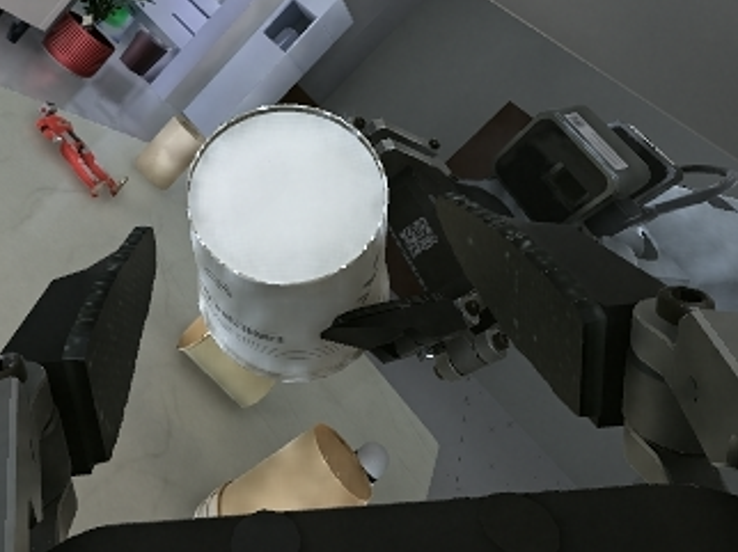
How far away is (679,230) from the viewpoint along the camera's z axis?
1.443 ft

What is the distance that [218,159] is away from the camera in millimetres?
135

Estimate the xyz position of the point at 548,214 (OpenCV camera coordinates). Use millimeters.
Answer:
(67, -33, 244)

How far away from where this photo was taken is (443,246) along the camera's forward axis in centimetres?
23.1

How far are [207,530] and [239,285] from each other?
0.085 metres

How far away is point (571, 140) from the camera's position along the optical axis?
22.5cm

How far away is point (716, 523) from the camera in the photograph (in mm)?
55

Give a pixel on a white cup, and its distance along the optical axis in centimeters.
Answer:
[322, 232], 13.3 centimeters

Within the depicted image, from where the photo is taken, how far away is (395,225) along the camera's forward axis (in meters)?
0.241

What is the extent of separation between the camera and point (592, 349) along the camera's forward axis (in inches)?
3.42

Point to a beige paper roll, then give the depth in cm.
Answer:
(177, 138), 71.7 cm

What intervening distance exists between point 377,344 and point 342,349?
0.015 metres

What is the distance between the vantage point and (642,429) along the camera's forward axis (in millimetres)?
85

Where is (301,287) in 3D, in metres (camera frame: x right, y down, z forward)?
(-0.019, 0.000, 0.126)

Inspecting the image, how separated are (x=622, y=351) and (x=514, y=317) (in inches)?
0.75

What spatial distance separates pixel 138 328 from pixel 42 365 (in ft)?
0.103
